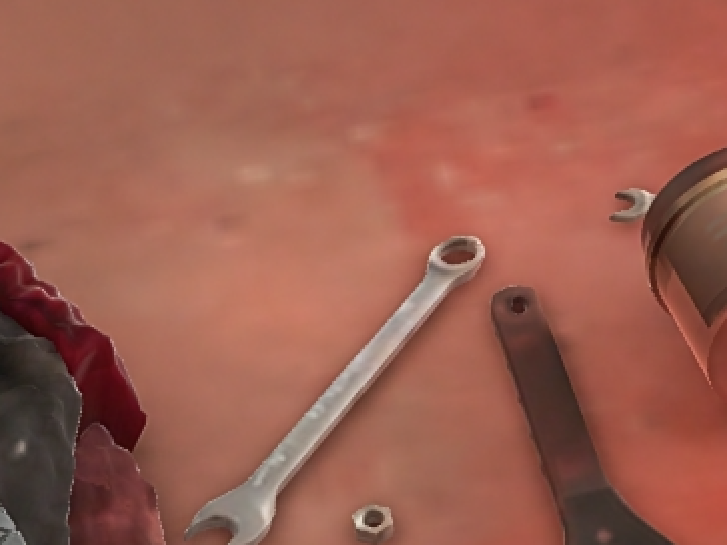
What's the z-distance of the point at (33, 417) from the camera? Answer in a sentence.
The z-distance from the camera to the point at (33, 417) is 1.69 m.

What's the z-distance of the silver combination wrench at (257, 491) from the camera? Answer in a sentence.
The z-distance from the camera to the silver combination wrench at (257, 491) is 1.75 m.

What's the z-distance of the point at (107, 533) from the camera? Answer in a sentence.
The z-distance from the camera to the point at (107, 533) is 1.72 m.

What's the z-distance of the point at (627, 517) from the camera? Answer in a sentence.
The z-distance from the camera to the point at (627, 517) is 1.72 m.

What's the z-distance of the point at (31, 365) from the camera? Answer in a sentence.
The z-distance from the camera to the point at (31, 365) is 1.70 m.

